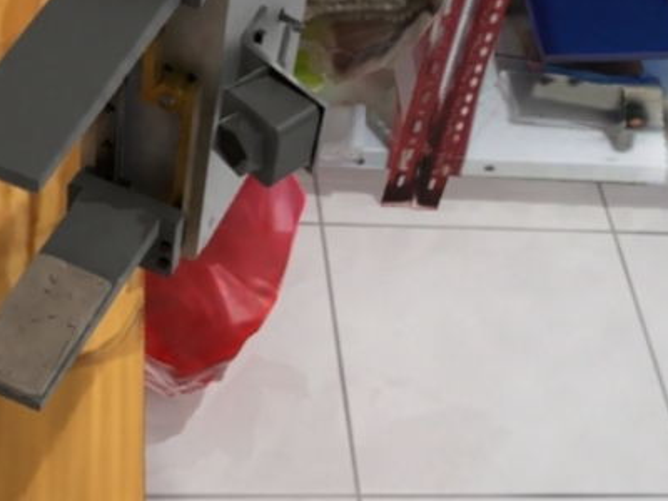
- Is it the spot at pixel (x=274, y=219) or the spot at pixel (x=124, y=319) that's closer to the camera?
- the spot at pixel (x=124, y=319)
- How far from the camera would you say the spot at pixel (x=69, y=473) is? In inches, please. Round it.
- ~22 in
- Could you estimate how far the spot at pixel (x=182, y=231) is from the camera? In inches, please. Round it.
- ~17 in
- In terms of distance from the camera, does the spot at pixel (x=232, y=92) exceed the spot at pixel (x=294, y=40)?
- no
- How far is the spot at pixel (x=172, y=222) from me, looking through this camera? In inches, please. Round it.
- ~16 in
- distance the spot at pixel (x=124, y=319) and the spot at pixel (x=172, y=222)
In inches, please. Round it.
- ~9 in
